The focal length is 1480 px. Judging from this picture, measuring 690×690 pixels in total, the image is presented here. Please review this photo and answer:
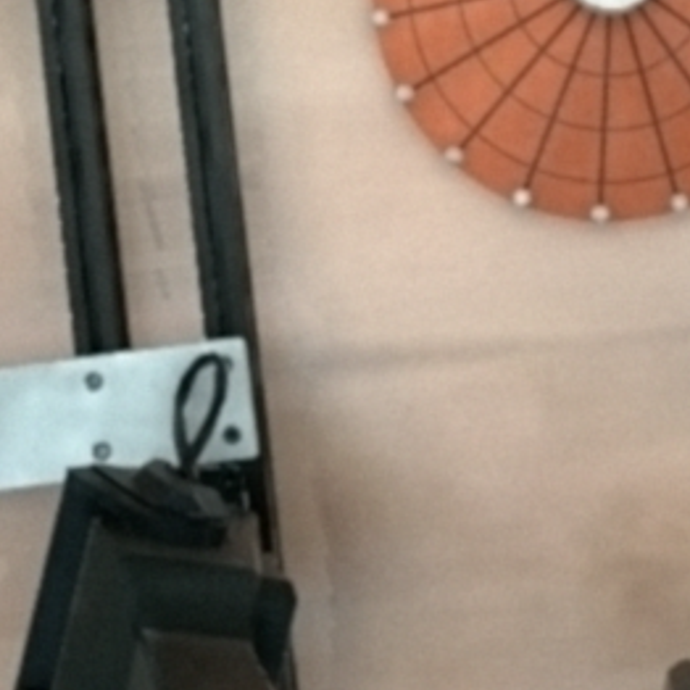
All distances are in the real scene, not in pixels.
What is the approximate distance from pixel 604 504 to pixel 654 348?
71 millimetres

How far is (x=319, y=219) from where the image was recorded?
65.4 cm

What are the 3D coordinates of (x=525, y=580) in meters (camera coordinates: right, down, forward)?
(0.079, 0.102, 0.655)

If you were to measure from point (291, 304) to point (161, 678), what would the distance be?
252 millimetres

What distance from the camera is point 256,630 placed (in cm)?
49.8

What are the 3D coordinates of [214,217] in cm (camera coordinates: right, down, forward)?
(-5.5, -5.5, 64.6)

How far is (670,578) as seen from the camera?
64.6 cm

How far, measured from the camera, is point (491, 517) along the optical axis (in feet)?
2.15

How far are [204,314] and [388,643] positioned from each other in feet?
0.54

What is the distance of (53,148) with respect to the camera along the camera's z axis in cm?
64.7

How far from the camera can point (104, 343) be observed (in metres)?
0.65

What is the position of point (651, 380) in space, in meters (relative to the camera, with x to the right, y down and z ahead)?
(0.133, 0.016, 0.640)

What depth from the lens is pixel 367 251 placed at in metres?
0.65

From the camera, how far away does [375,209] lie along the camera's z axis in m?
0.65

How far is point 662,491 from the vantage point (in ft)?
2.11
